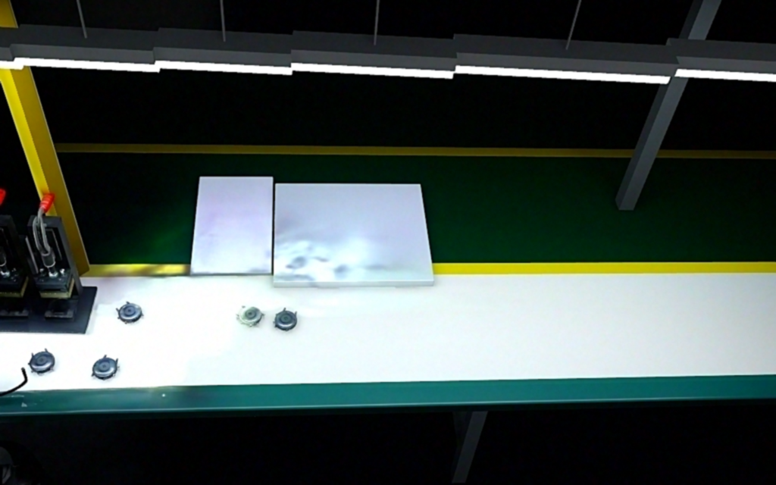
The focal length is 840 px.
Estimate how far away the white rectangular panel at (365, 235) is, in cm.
207.3
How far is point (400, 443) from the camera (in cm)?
255.7
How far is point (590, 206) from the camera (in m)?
2.247
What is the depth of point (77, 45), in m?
1.215
